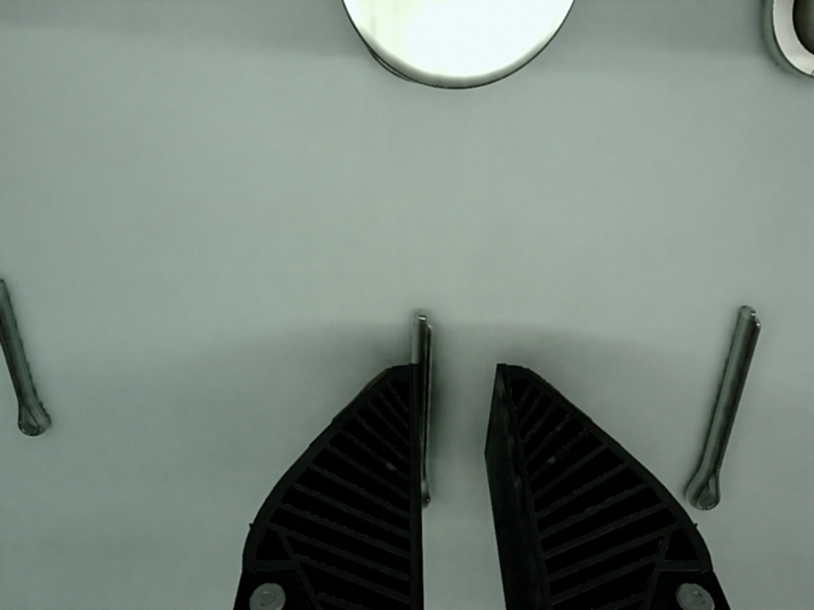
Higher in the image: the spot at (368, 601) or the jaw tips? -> the jaw tips
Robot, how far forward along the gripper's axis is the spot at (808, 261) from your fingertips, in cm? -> 2.1 centimeters
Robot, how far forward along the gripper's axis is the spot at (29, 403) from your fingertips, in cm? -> 1.2 centimeters
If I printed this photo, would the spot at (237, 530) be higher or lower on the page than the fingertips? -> lower
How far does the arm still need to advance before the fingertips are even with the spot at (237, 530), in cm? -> 0.6 centimeters
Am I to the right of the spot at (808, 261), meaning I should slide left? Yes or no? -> no
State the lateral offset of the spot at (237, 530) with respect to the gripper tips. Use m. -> left 0.048 meters
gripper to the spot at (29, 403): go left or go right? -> left
